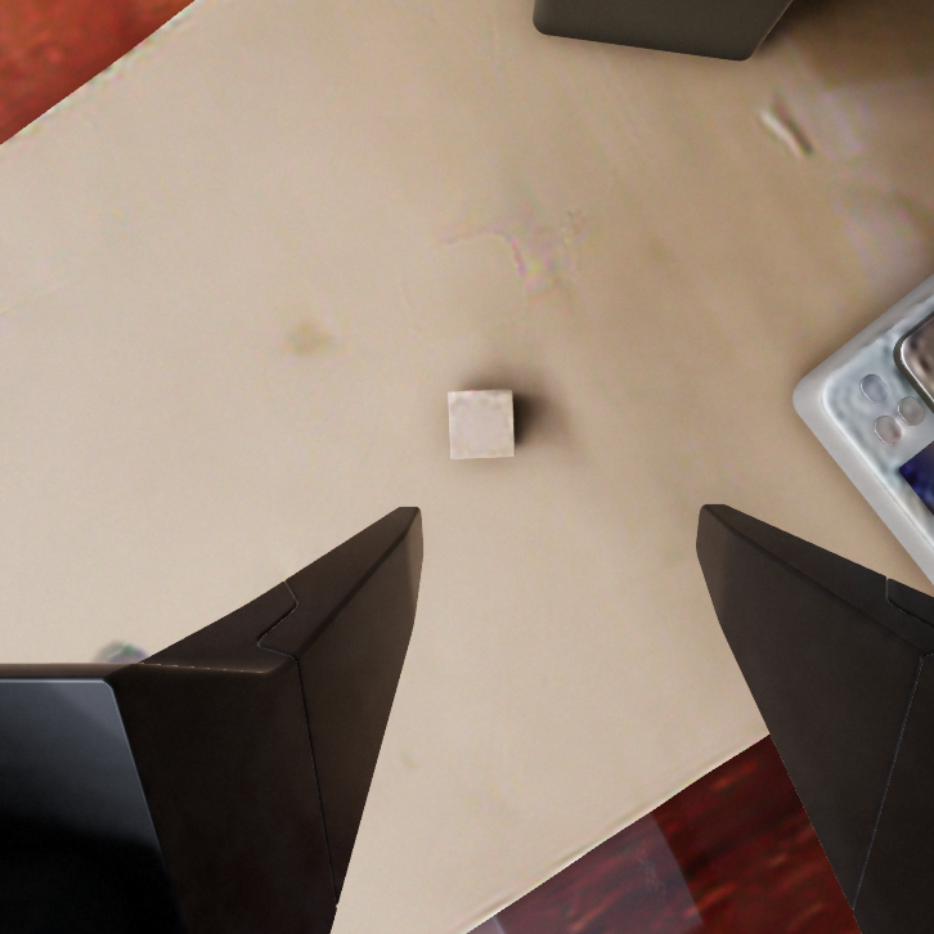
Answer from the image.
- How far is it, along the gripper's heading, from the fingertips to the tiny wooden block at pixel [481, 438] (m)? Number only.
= 0.05
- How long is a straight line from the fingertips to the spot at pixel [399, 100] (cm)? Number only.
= 14
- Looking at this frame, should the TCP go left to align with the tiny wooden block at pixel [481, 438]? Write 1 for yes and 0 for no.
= 1
